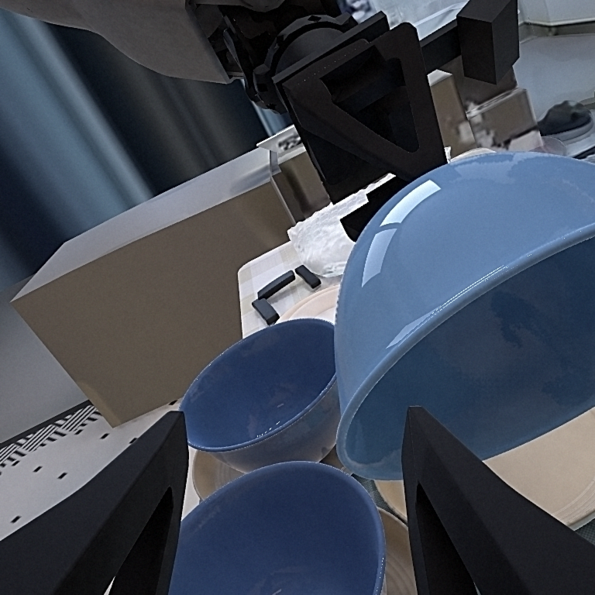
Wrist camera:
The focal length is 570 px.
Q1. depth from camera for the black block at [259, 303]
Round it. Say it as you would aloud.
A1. One hundred four centimetres

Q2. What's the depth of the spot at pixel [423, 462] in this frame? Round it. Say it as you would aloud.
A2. Ten centimetres

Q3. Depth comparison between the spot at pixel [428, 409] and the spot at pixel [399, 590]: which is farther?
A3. The spot at pixel [399, 590]

